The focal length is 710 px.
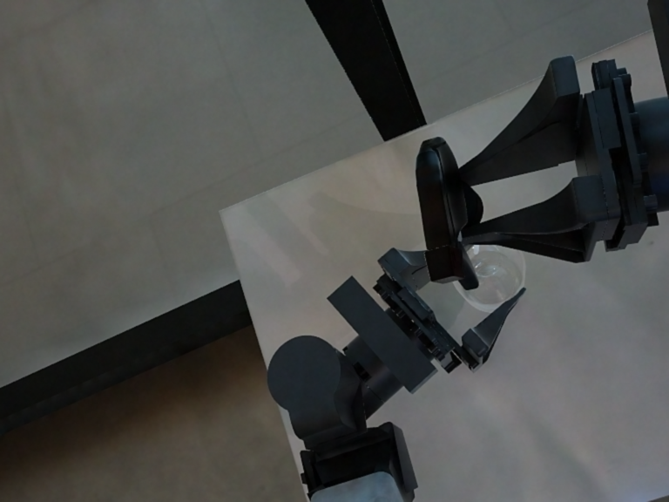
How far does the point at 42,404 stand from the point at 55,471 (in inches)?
7.37

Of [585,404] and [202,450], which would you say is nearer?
[585,404]

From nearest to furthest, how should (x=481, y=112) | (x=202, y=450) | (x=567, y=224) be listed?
(x=567, y=224) < (x=481, y=112) < (x=202, y=450)

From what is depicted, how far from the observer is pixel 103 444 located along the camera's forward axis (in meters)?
1.58

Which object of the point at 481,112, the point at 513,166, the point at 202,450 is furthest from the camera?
the point at 202,450

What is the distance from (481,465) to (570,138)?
1.291ft

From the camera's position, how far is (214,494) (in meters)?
1.50

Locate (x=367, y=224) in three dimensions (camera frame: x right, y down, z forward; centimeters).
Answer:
(3.4, -2.8, 74.6)

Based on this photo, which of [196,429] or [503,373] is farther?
[196,429]

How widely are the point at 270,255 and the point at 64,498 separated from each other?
1112 millimetres

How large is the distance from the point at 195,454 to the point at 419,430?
3.099 feet

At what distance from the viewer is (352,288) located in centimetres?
51.9

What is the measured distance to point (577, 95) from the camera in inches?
13.08

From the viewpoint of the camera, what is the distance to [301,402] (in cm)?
51.0

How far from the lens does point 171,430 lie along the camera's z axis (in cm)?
154.5

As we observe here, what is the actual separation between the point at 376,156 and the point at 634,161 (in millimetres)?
455

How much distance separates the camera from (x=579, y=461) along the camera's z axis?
0.66m

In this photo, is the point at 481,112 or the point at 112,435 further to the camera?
the point at 112,435

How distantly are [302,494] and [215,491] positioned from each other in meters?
0.19

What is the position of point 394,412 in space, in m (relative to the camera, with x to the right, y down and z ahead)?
(0.059, 0.160, 0.705)

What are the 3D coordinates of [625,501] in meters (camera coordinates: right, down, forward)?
(0.261, 0.225, 0.640)

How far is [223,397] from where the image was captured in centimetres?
152.8

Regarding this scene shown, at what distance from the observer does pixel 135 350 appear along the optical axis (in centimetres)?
144.4
